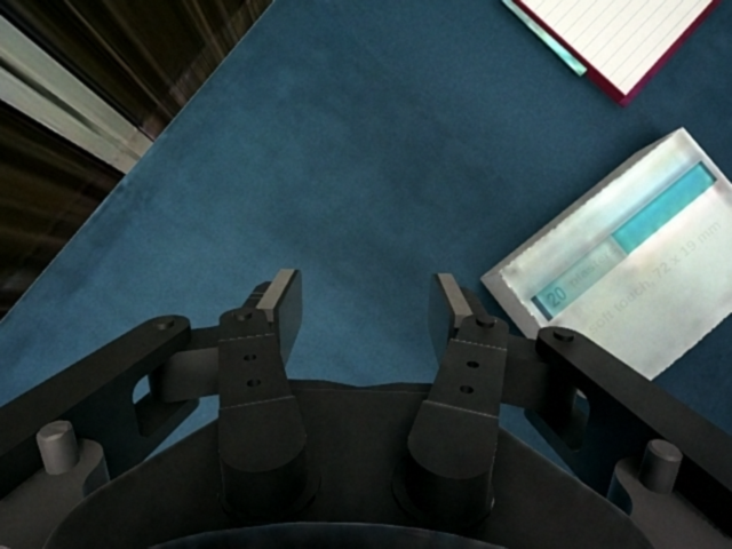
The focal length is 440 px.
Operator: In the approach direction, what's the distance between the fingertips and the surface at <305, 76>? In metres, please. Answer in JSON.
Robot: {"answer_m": 0.166}
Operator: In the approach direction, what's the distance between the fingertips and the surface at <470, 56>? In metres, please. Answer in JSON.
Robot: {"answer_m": 0.177}
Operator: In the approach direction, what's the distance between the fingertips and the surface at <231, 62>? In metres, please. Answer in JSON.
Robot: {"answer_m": 0.167}
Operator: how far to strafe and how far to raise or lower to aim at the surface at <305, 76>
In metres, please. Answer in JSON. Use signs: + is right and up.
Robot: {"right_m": -0.042, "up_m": 0.086}
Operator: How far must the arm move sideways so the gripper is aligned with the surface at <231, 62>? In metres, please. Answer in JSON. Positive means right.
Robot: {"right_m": -0.090}
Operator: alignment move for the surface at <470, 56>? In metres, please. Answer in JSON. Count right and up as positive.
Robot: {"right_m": 0.066, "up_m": 0.098}
